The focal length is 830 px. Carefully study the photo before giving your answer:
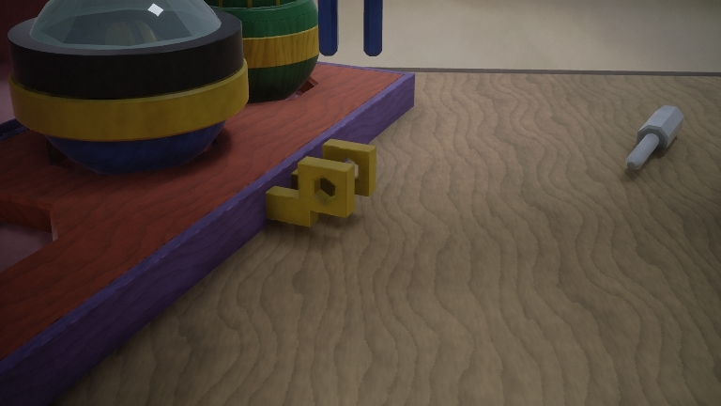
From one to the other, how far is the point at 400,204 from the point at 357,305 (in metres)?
0.069

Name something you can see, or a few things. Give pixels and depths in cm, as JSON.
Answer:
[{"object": "pin", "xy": [659, 133], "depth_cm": 33.1}, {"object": "round container", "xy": [150, 125], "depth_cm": 25.7}, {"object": "blue rod", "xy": [324, 35], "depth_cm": 14.9}]

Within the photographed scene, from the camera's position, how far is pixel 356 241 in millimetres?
266

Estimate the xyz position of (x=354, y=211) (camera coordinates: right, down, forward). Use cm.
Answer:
(-0.2, 0.3, 28.5)

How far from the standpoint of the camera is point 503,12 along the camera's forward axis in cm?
197.0

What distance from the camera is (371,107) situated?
34.1 cm

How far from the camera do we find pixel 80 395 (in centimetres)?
19.4

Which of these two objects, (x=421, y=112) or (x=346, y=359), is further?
(x=421, y=112)

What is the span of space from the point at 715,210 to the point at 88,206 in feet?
0.687

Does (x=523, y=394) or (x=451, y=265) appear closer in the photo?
(x=523, y=394)

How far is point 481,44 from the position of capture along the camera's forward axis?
168.8 centimetres

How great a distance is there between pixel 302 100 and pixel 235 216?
0.105 m

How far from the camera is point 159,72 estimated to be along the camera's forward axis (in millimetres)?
254

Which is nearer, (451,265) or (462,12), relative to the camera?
(451,265)

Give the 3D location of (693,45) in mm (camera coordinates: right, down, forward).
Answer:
(680, -321, 1692)

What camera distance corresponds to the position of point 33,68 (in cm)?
25.6

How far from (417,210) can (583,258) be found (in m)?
0.060

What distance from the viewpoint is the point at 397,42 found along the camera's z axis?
1.698m
